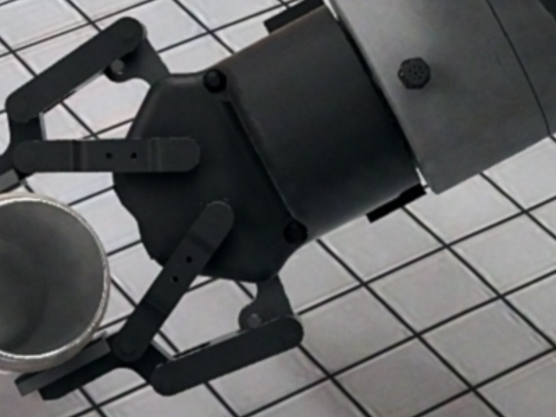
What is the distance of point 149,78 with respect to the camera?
32.57 inches

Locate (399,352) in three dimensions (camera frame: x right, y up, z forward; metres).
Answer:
(0.052, -0.062, 0.978)

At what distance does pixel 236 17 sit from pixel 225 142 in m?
0.34

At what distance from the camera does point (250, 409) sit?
3.105 ft

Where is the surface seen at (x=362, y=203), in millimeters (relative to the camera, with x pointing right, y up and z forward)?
(30, 2, 815)

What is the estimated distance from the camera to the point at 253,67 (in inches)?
31.79

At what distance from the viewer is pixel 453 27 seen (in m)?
0.79

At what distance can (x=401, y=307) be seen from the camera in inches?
39.32

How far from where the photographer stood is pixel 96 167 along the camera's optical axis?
81.6 cm

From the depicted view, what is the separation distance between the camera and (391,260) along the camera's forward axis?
3.351 feet

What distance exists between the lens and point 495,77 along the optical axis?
78.9 cm

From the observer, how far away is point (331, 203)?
0.81 m

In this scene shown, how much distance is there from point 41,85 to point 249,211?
8.9 cm

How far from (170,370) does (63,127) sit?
28.0cm

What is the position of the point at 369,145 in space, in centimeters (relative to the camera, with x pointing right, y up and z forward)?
(3.2, 2.2, 79.8)
